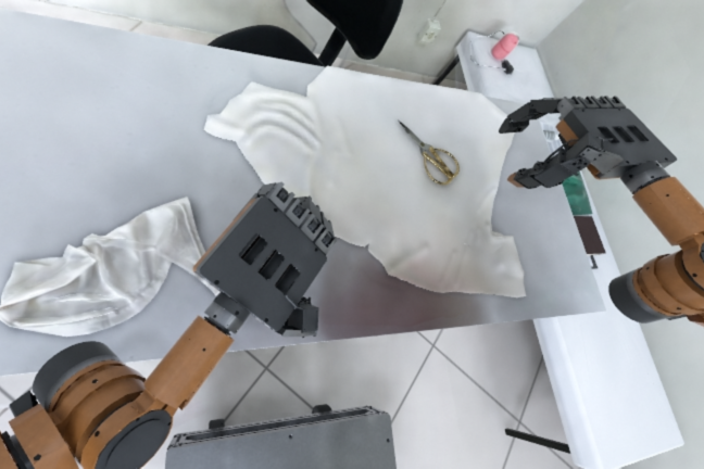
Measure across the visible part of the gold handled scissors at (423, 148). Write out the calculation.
Physical size: about 15.9 cm
Edges: (404, 129), (453, 178)
Apparent size = sqrt((453 - 404)^2 + (178 - 129)^2) = 69 px
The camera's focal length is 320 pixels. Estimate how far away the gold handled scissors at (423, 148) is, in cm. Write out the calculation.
Depth = focal length * physical size / apparent size = 320 * 15.9 / 69 = 73.7 cm
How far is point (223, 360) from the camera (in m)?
1.119
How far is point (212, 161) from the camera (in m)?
0.575
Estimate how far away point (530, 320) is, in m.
1.592
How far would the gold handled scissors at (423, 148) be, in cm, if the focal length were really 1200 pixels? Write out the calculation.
Depth = focal length * physical size / apparent size = 1200 * 15.9 / 69 = 276.5 cm
